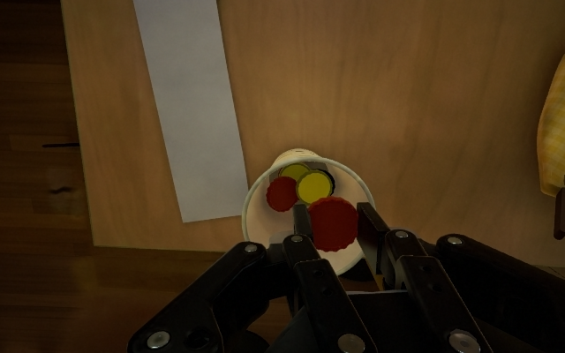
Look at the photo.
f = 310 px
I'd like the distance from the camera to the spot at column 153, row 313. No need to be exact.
Maybe 124 centimetres.
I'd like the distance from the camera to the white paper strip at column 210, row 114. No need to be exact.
Maybe 29 centimetres.
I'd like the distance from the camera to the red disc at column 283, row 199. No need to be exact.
Maybe 27 centimetres.
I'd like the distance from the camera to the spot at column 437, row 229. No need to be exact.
Maybe 33 centimetres.
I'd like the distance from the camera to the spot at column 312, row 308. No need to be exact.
Maybe 8 centimetres.
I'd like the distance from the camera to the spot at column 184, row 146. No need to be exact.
Maybe 30 centimetres.
